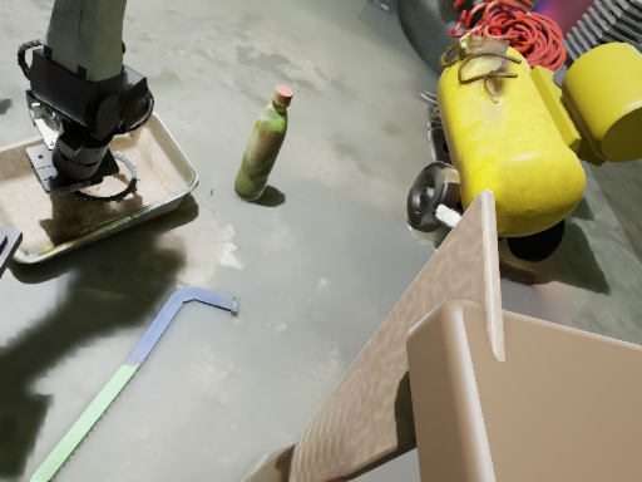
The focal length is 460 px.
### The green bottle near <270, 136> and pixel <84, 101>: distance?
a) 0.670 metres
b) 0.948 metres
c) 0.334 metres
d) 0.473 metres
c)

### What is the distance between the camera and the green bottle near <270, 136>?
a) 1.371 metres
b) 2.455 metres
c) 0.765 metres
c)

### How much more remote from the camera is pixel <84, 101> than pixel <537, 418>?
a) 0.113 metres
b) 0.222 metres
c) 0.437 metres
b)

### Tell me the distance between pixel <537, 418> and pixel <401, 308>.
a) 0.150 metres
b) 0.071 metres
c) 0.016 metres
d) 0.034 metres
a)

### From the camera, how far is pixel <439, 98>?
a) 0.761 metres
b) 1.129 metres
b)

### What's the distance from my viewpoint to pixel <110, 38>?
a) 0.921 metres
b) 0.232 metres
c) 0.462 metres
c)

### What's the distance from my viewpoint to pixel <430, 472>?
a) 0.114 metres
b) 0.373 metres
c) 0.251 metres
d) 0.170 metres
c)

